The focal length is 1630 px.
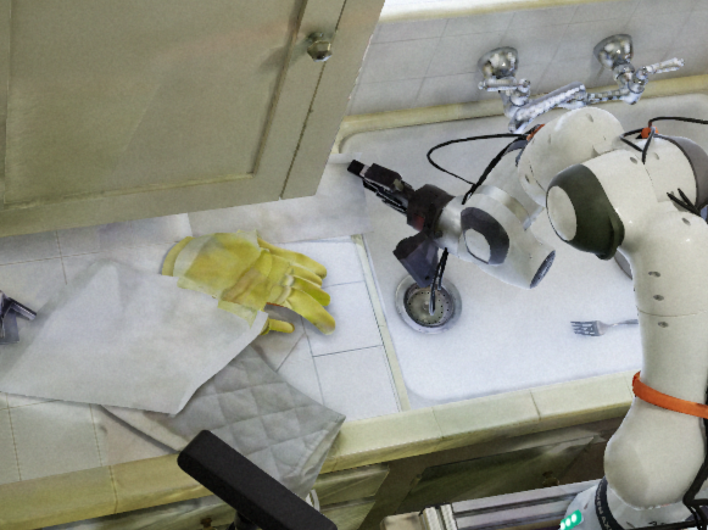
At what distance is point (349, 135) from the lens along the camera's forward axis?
2.611 meters

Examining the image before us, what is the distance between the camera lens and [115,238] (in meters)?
2.426

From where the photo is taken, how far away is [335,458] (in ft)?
7.634

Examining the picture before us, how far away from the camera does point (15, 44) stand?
1664 mm

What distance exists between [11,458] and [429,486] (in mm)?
701

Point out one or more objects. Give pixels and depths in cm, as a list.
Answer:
- yellow gloves [233,283]: 237.3 cm
- white sheet [127,363]: 231.2 cm

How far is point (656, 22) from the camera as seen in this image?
102.01 inches

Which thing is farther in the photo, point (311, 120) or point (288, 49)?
point (311, 120)

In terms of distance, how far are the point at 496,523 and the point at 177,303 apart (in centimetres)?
55.4

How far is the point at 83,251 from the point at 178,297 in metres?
0.161

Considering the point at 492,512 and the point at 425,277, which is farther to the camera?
the point at 425,277

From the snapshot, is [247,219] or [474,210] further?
[247,219]

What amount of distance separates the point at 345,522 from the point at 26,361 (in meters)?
0.605

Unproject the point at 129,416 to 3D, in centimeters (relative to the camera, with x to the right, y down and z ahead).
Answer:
(-31.1, 21.0, 228.7)

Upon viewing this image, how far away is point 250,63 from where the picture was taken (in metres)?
1.810

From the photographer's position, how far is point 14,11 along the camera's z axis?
1613 mm

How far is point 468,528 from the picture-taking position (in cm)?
228.3

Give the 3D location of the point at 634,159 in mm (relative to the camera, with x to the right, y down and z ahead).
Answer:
(340, -128, 1959)
